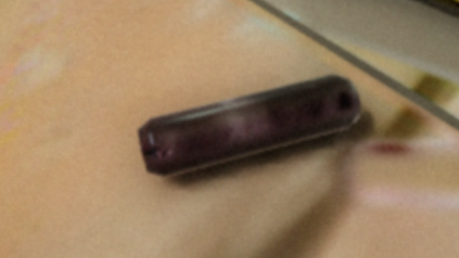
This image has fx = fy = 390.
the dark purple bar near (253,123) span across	11 mm.
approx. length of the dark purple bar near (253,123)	45 mm.
